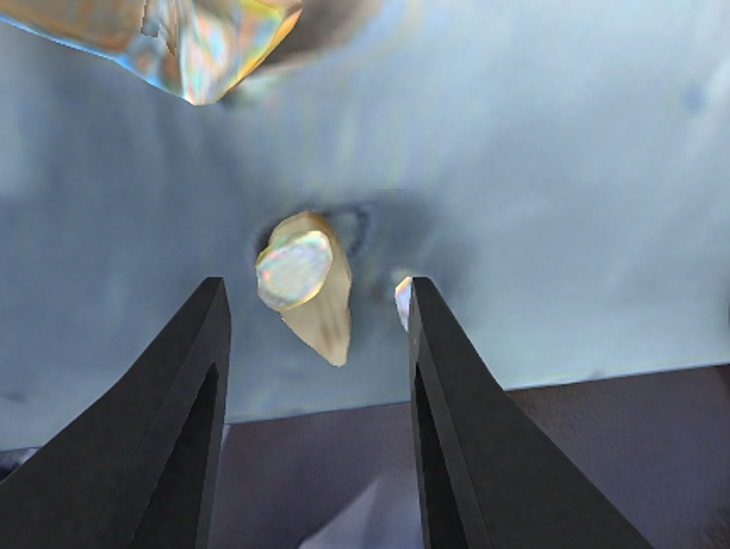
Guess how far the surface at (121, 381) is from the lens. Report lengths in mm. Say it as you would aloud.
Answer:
Eighty-six millimetres
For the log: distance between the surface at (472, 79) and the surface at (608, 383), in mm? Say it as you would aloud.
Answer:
Four hundred thirty-seven millimetres
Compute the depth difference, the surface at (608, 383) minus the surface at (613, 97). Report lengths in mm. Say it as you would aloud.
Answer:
Three hundred eighty-seven millimetres
